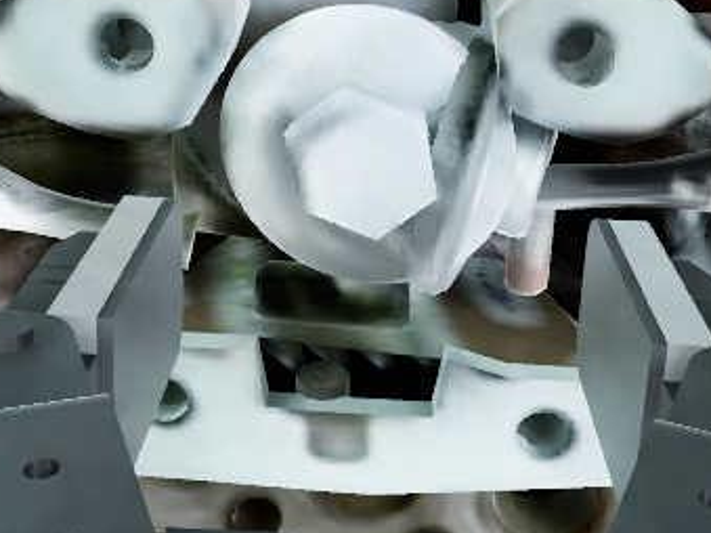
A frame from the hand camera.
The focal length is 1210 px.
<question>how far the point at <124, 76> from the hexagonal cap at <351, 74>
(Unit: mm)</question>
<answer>30 mm</answer>
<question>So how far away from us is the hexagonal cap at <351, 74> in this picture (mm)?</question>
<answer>159 mm</answer>
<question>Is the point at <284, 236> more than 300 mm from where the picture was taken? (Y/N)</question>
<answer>N</answer>
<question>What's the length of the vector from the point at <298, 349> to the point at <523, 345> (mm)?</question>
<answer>46 mm</answer>
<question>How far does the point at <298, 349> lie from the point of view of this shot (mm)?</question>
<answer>214 mm</answer>
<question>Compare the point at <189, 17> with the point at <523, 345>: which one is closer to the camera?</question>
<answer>the point at <189, 17></answer>
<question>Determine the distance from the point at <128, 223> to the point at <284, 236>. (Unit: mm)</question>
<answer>33 mm</answer>
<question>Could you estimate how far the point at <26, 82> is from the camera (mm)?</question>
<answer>162 mm</answer>
